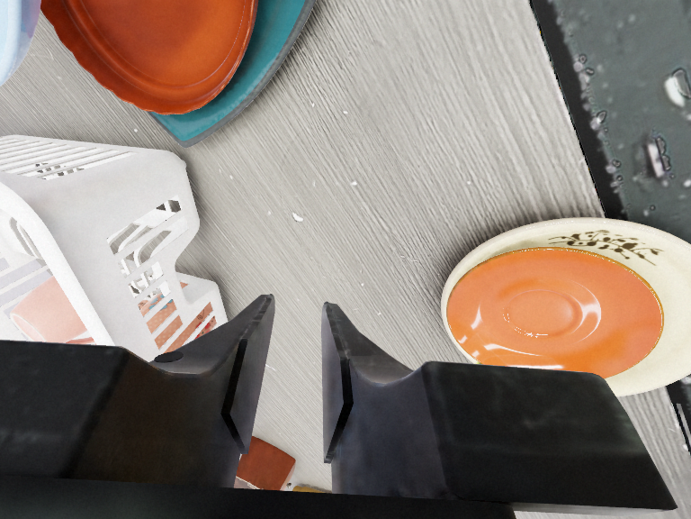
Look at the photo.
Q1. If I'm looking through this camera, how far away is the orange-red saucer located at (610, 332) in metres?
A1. 0.238 metres

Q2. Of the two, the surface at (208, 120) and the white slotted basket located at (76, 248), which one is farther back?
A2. the surface at (208, 120)

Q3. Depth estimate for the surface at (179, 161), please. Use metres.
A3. 0.272 metres

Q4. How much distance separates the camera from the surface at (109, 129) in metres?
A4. 0.303 metres

